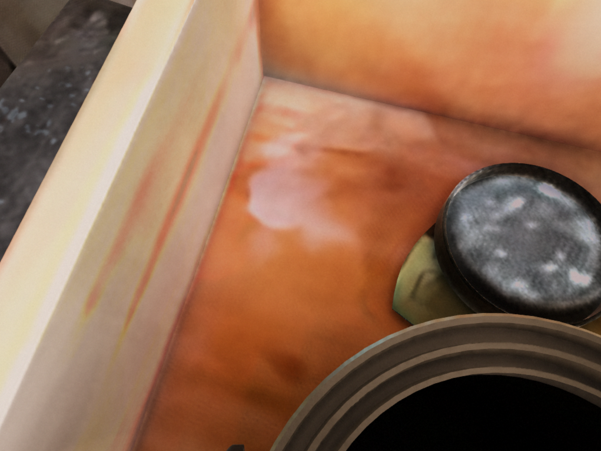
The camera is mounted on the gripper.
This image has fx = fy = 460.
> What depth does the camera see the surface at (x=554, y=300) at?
23.4 cm
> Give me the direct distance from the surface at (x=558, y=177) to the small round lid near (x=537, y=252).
4.5 cm
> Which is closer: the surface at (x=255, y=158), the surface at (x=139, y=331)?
The surface at (x=139, y=331)
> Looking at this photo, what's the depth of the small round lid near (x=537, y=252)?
24.6 cm
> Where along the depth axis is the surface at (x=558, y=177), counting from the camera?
25.8 cm
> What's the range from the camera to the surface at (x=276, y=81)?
29.7 cm
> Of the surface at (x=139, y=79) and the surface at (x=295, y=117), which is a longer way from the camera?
The surface at (x=295, y=117)
